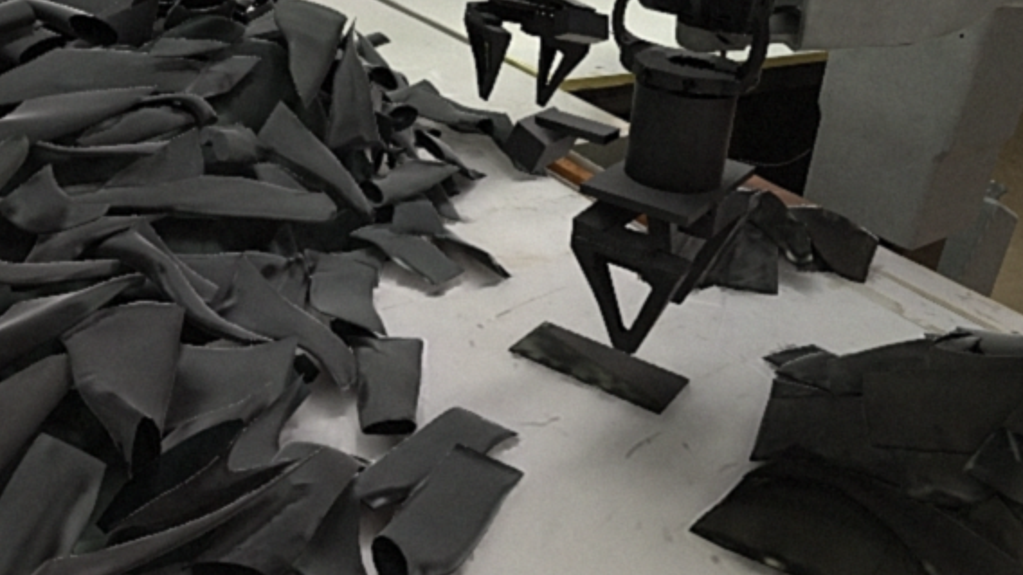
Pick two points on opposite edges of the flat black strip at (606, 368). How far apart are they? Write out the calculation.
True size ≈ 11.5 cm
Opposite edges: (524, 335), (675, 397)
Apparent size = √((675 − 524)² + (397 − 335)²) = 163 px
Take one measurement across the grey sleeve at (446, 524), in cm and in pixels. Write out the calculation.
True size ≈ 4.1 cm
Opposite edges: (410, 495), (475, 547)
Apparent size = √((475 − 410)² + (547 − 495)²) = 83 px
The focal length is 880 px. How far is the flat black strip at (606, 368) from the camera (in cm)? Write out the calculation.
Distance from the camera = focal length × true size ÷ apparent size = 880 × 11.5 ÷ 163 = 62.1 cm
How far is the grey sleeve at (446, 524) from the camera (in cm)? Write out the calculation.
Distance from the camera = focal length × true size ÷ apparent size = 880 × 4.1 ÷ 83 = 43.5 cm
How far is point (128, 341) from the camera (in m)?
0.429
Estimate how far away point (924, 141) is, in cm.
97.4
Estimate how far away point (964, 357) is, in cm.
56.5
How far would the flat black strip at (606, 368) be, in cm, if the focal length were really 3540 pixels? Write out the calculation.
Distance from the camera = focal length × true size ÷ apparent size = 3540 × 11.5 ÷ 163 = 249.8 cm
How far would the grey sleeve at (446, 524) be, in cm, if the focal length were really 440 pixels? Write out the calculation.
Distance from the camera = focal length × true size ÷ apparent size = 440 × 4.1 ÷ 83 = 21.7 cm
